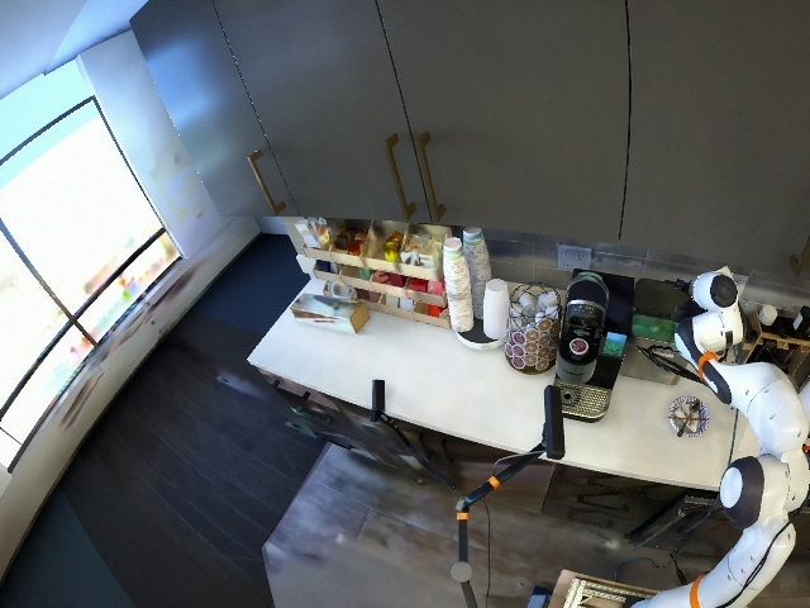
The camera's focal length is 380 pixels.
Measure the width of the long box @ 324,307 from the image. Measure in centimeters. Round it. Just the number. 14
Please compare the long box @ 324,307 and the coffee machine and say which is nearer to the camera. coffee machine
